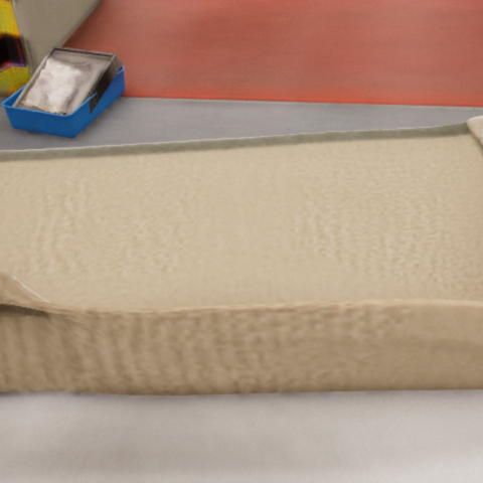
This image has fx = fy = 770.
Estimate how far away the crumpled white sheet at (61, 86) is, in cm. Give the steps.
Real span ≈ 10.6 cm
Edge pixels: (40, 73), (75, 95)
Span in pixels = √((75 − 40)² + (95 − 73)²) = 41 px
Distance from the camera = focal length × real span ÷ span in pixels = 770 × 10.6 ÷ 41 = 199.1 cm
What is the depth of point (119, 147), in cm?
33.0
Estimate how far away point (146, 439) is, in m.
0.214
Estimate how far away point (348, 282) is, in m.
0.252
